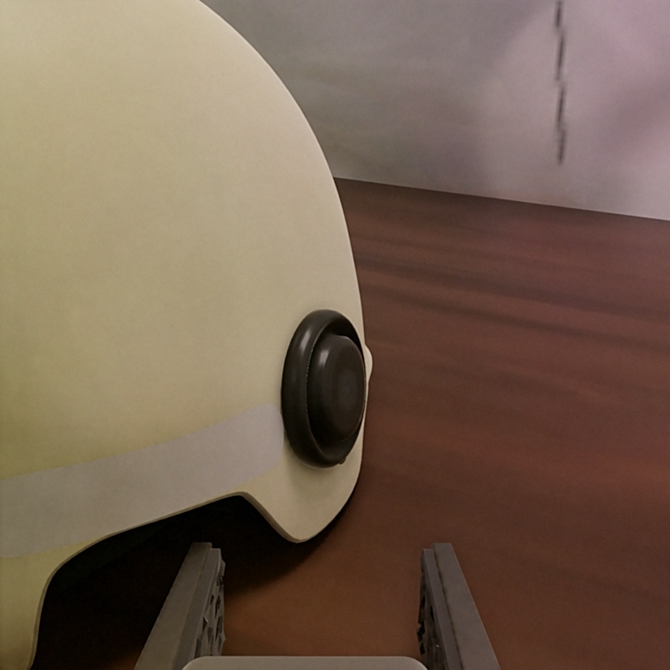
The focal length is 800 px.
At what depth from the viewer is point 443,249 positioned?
42.5 centimetres

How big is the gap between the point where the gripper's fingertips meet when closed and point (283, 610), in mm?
24

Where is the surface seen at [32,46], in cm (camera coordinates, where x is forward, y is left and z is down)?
(14.7, 5.5, -5.3)

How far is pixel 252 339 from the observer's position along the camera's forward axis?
17.9 centimetres

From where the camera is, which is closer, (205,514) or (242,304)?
(242,304)

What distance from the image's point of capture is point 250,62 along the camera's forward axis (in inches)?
7.91

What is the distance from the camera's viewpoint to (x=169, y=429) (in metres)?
0.161

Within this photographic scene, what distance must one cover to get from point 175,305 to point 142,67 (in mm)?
49

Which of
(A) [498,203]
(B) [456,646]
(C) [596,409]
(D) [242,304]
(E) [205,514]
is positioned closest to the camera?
(B) [456,646]

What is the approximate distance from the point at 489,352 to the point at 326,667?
0.253 meters

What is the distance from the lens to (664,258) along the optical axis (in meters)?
0.414

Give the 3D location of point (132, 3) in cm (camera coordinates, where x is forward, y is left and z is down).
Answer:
(17.0, 4.3, -7.0)

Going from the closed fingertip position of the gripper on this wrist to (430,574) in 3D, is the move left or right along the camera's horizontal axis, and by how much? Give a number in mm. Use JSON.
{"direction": "right", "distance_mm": 21}

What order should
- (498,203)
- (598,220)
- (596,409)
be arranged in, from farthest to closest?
(498,203)
(598,220)
(596,409)

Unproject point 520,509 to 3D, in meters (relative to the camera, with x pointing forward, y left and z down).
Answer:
(0.225, -0.052, 0.049)

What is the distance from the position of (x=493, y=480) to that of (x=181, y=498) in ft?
0.349

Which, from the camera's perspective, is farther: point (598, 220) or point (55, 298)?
point (598, 220)

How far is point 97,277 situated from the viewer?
148mm

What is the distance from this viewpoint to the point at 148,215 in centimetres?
15.5

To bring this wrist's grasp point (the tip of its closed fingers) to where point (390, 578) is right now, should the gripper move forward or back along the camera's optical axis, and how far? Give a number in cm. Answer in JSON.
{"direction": "forward", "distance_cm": 2.9}

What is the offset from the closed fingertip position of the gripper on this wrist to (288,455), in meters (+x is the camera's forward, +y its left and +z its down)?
(0.022, 0.008, -0.026)

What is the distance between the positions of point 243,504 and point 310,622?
45mm

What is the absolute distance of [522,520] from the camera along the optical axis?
221 mm

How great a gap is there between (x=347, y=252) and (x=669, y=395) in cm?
13.2

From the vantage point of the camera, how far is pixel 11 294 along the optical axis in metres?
0.139

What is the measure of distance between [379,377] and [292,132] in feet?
0.379

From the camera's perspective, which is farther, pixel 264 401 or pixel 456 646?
pixel 264 401
